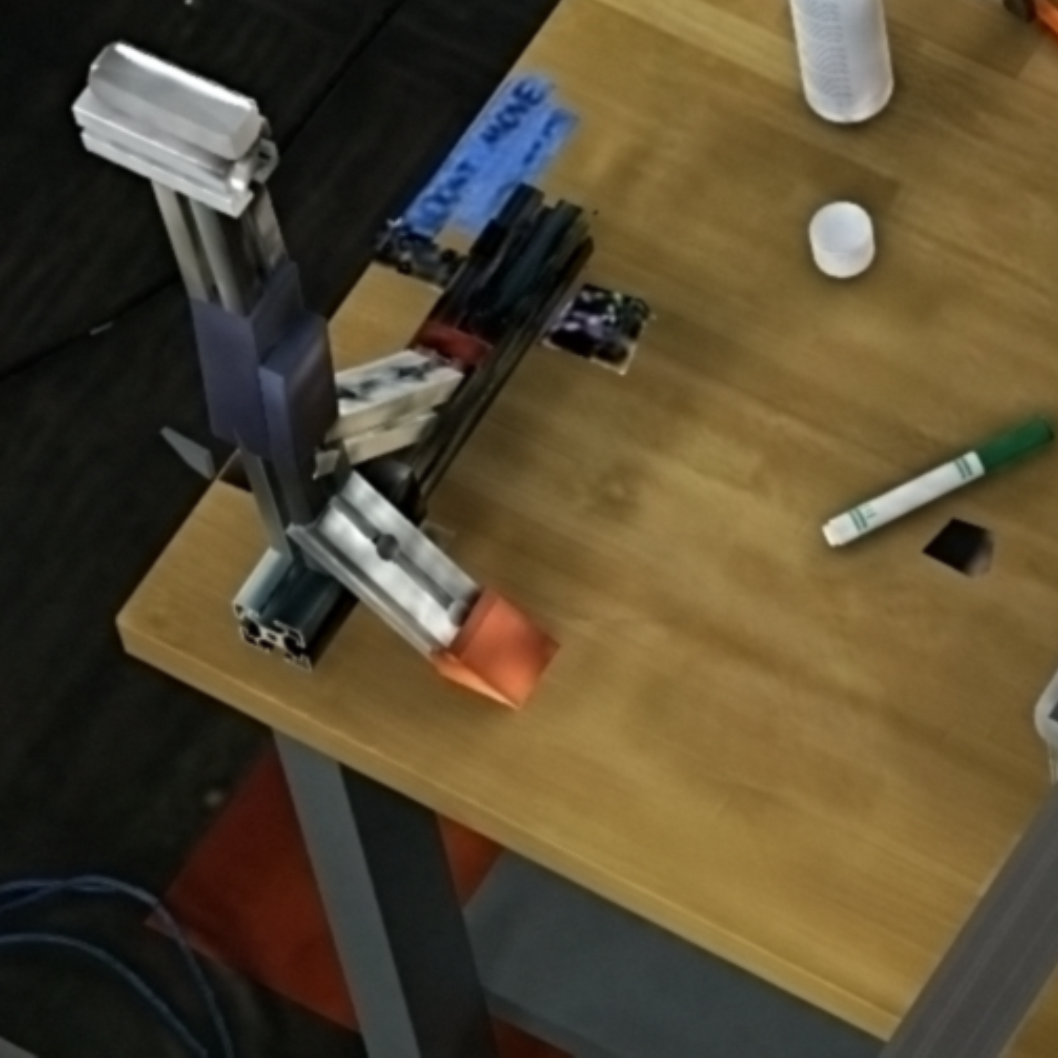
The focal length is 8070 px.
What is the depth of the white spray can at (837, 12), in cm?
444.3
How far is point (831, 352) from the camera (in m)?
4.43
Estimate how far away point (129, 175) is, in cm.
544.1
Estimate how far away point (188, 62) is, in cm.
548.7
